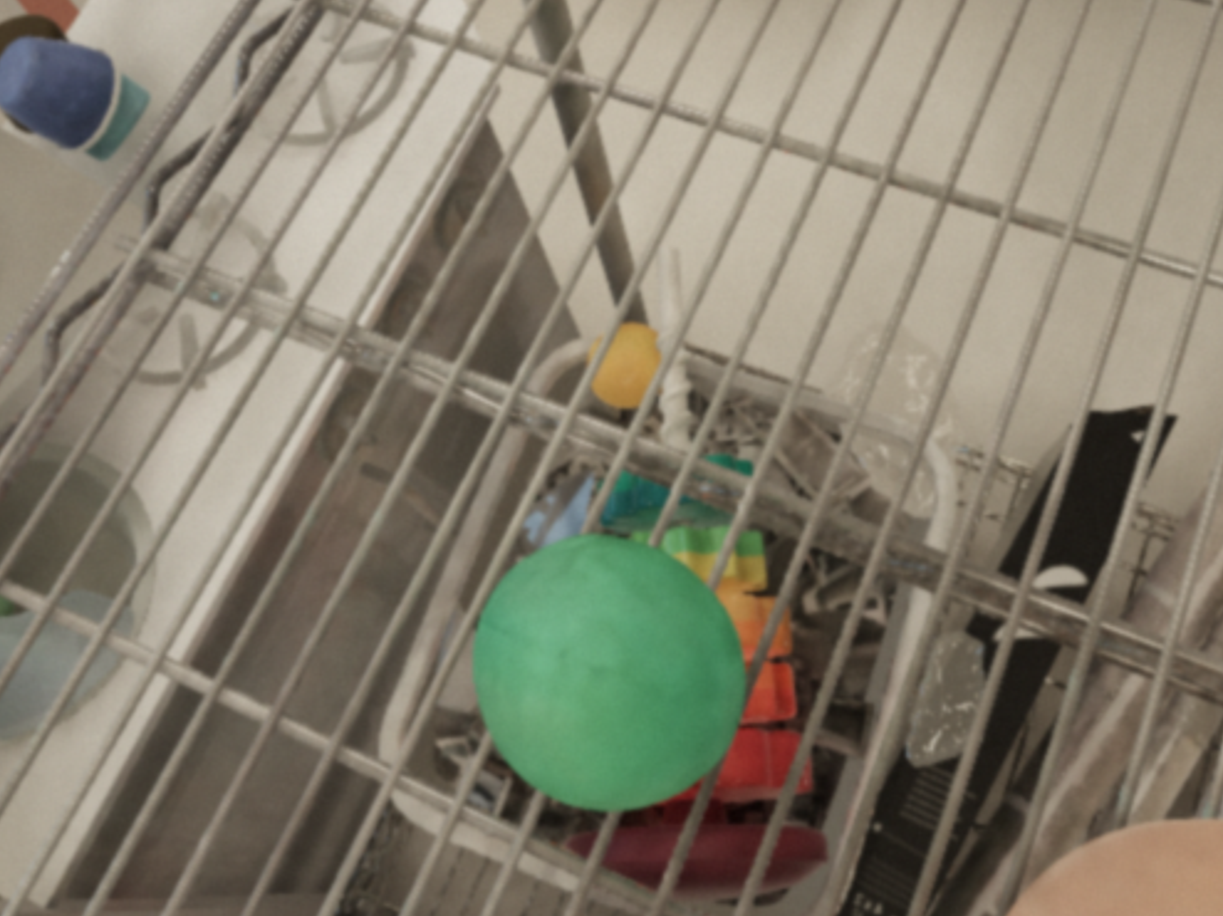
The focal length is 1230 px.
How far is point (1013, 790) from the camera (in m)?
0.82
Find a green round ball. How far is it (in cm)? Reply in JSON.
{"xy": [622, 679], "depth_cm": 27.8}
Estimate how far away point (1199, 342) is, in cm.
112.9
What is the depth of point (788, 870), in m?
0.67
